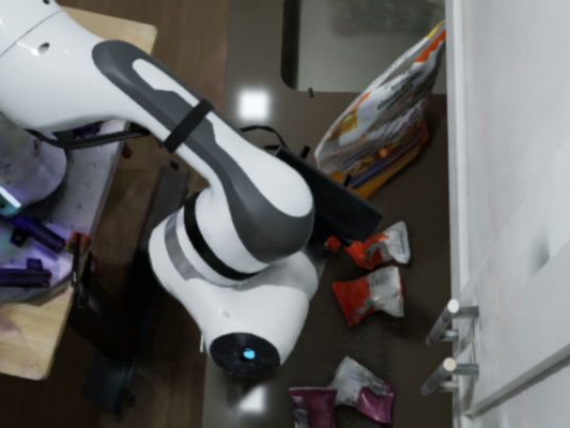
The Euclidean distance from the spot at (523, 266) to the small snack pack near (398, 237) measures 2.5 feet.
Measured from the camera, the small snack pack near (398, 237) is 4.4 feet away.
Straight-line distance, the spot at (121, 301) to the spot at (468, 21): 5.0 feet.
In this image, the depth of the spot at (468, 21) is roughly 2.9 feet.
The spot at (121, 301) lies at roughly 7.3 feet from the camera.
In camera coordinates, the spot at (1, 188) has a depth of 4.6 feet.
